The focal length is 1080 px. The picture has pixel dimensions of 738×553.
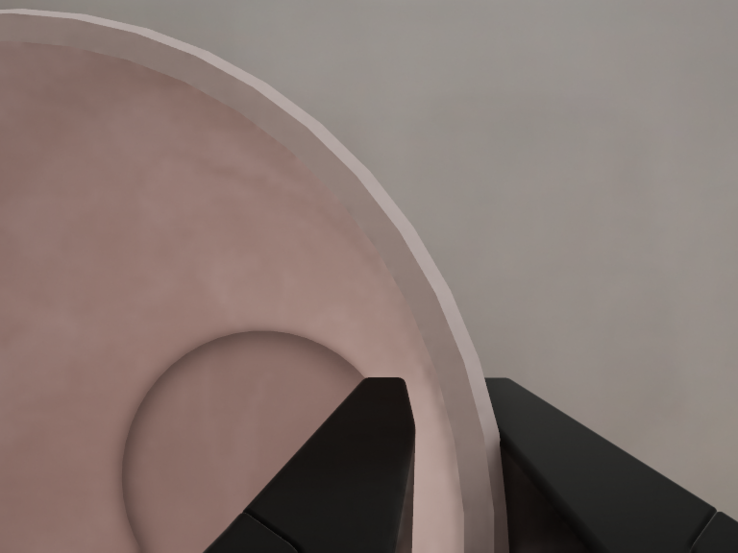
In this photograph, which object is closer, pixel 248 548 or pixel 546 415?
pixel 248 548

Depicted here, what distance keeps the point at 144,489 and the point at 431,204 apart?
0.084 meters

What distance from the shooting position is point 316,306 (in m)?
0.170

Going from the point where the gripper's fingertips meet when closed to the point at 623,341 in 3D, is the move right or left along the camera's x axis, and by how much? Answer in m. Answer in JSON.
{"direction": "right", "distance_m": 0.046}

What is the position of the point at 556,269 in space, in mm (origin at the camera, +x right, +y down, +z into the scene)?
(39, -2, 228)

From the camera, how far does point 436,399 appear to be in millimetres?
99

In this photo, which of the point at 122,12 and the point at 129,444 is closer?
the point at 129,444

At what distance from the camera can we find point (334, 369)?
204 millimetres

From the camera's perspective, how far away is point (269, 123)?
0.092 meters

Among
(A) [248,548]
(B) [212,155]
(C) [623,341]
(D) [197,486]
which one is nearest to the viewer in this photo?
(A) [248,548]

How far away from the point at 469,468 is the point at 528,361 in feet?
0.464

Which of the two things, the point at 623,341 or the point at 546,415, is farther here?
the point at 623,341

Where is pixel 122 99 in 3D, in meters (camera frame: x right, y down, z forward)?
(-0.024, -0.018, 0.107)

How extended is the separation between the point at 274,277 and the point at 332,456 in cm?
8.4

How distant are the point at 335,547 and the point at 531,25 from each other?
7.43 inches

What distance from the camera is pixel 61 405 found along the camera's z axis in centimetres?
18.3

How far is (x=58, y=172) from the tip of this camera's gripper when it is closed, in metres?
0.056

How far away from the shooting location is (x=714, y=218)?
0.227m

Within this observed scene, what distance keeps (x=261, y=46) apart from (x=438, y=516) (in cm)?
14.8

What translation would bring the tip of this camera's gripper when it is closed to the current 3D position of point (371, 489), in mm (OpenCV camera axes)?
(-6, 0, -32)

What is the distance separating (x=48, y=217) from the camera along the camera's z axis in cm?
14.1

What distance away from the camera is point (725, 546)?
68 mm

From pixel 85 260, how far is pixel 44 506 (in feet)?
0.162

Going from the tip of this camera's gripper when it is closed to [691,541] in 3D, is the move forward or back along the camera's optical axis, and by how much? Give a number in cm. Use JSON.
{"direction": "back", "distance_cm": 3.9}

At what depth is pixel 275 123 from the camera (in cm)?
9.2

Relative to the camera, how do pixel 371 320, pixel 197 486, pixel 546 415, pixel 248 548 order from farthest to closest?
pixel 197 486, pixel 371 320, pixel 546 415, pixel 248 548

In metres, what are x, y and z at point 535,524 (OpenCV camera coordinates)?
(0.012, 0.018, 0.079)
